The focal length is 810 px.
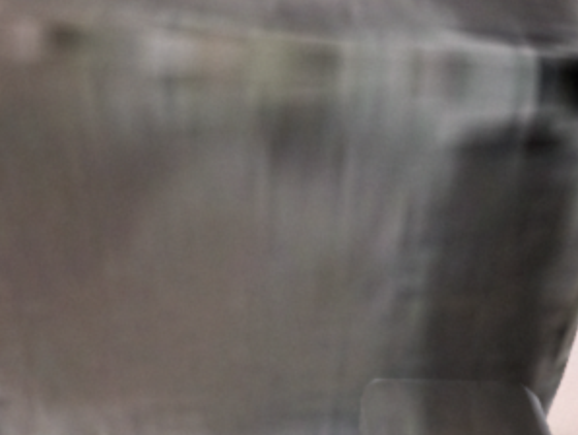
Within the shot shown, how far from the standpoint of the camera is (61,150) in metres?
0.05

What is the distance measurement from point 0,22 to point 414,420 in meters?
0.04

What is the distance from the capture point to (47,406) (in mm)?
69

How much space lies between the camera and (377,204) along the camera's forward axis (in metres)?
0.06

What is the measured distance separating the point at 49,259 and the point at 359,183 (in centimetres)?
2.3

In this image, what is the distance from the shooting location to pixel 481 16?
0.06m

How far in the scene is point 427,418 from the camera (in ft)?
0.20

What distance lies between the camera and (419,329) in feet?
0.21

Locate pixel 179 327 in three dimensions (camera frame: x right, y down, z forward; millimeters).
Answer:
(-9, 9, 63)

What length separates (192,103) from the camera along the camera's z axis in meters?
0.05

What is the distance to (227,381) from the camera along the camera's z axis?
0.07 metres

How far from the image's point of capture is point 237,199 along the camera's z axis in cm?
5.6

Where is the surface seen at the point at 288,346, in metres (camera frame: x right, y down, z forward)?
(0.000, 0.010, 0.065)

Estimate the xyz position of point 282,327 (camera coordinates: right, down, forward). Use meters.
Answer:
(-0.001, 0.009, 0.064)
